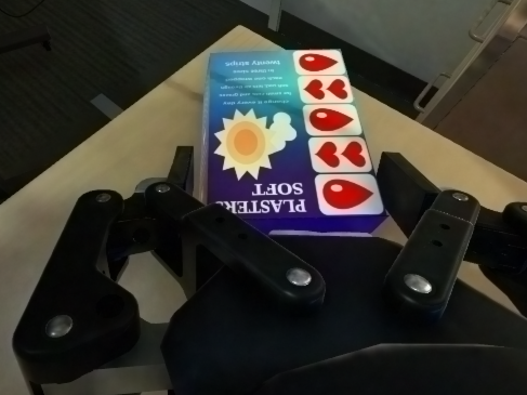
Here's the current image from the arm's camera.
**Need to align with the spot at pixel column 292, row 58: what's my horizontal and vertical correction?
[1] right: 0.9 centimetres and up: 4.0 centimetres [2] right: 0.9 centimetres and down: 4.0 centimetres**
[1]

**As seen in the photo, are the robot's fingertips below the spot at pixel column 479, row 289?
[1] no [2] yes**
[1]

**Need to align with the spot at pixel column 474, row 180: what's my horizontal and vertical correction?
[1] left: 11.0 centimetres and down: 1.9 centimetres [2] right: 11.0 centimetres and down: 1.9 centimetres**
[2]

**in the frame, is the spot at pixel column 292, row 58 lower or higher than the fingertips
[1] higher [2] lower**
[1]

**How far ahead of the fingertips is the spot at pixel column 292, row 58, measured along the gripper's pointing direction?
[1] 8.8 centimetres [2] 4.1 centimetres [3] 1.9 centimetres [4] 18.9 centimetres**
[2]

